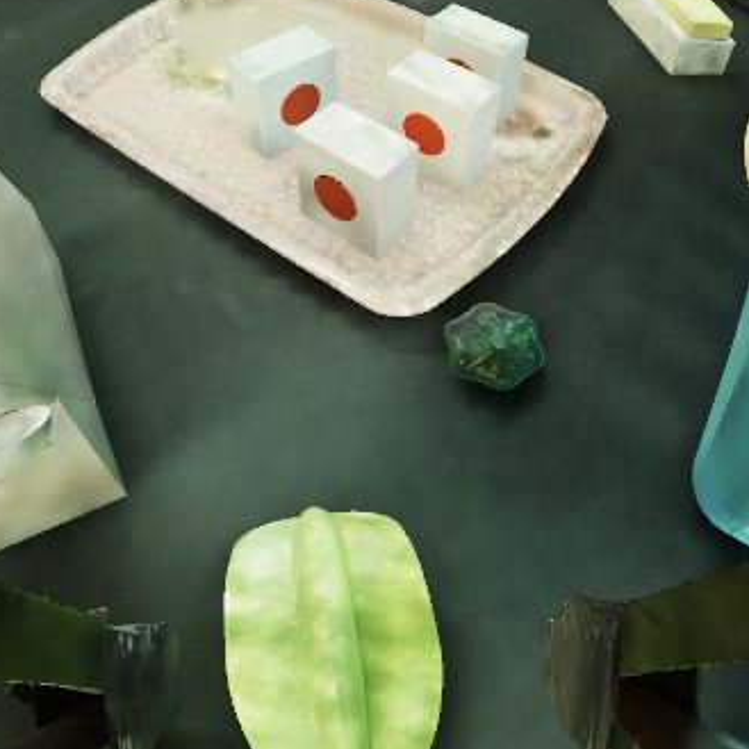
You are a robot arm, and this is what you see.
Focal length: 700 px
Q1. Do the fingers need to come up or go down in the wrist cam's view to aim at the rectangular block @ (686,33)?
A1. up

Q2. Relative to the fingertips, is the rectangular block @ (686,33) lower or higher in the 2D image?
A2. higher

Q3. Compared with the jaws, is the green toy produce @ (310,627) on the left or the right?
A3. left

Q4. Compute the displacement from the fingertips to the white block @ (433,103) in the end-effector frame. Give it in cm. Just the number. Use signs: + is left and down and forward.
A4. [-2.5, -14.6, 10.4]

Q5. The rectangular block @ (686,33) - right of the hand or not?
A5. yes

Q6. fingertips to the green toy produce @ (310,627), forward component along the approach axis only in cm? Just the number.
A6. 3.1

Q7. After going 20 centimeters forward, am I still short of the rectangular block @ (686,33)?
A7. no

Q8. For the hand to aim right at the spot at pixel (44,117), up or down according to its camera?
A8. up

